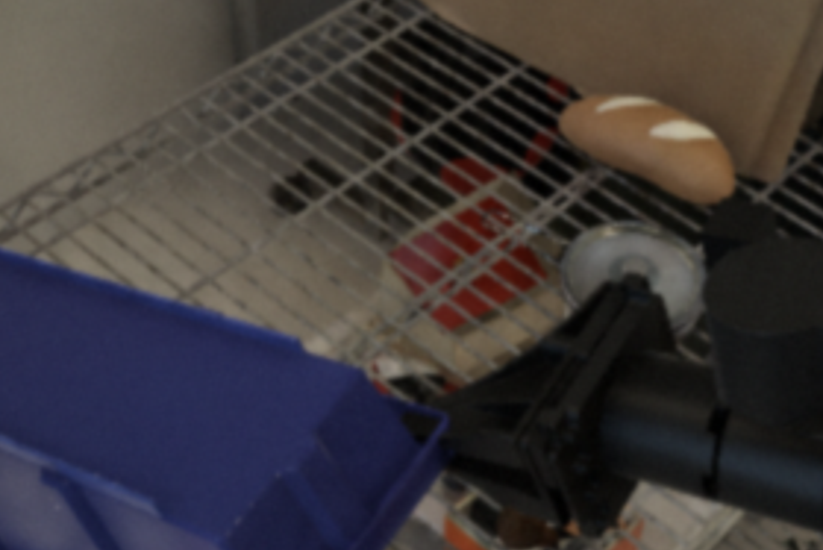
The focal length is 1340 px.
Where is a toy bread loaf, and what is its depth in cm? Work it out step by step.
Pixel: (648, 136)
Edge pixels: (570, 104), (734, 179)
Apparent size = sqrt((734 - 570)^2 + (179 - 104)^2) = 180 px
Physical size: about 13.8 cm
Depth = focal length * physical size / apparent size = 1340 * 13.8 / 180 = 102.7 cm
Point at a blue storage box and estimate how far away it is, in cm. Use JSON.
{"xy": [174, 419], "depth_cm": 57.9}
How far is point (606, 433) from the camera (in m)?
0.571
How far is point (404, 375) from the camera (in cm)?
128.4
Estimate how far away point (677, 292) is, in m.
0.894
